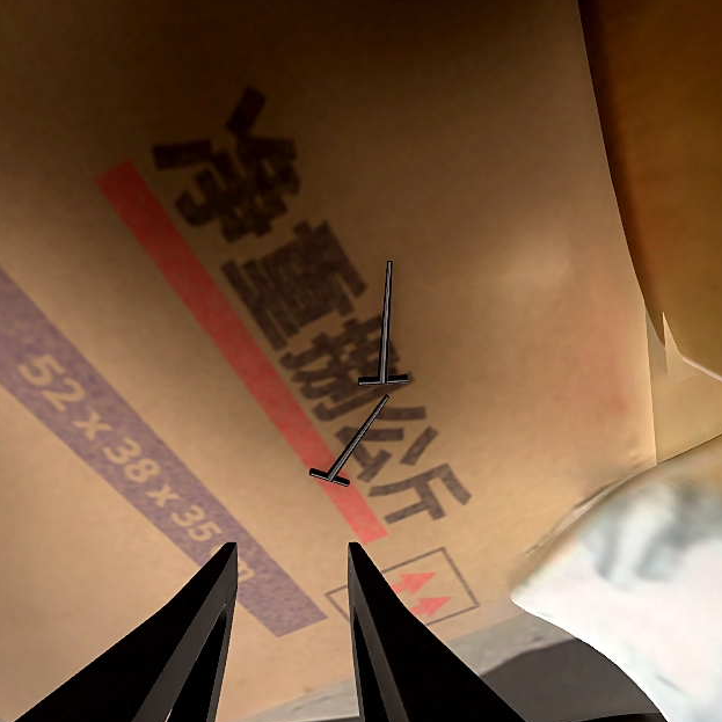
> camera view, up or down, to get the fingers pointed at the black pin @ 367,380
up
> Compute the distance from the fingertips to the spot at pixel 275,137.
16.0 centimeters
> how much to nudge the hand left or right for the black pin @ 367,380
right by 3.7 centimeters
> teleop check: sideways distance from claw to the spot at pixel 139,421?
left by 9.6 centimeters
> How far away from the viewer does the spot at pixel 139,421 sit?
21.8 centimeters
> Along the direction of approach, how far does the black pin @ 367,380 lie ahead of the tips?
10.5 centimeters
